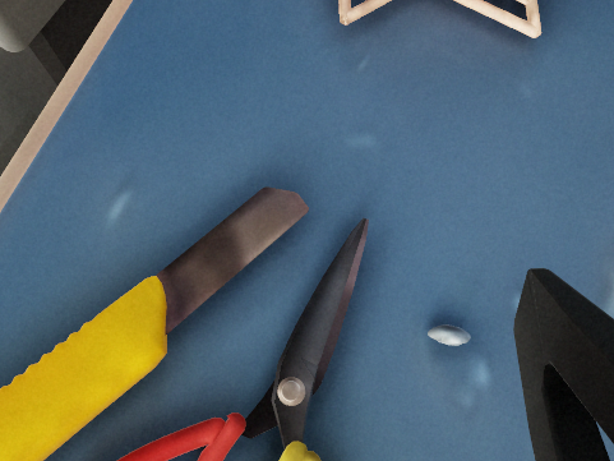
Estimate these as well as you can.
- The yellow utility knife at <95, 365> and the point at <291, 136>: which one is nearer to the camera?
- The yellow utility knife at <95, 365>
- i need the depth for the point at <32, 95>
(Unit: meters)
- Roughly 0.681m
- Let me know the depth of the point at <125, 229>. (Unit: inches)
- Roughly 10.1in
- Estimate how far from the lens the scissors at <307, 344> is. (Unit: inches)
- Roughly 9.4in
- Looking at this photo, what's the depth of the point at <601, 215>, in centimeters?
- Roughly 25.8cm
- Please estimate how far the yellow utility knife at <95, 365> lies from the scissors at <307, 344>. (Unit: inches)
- Roughly 2.7in
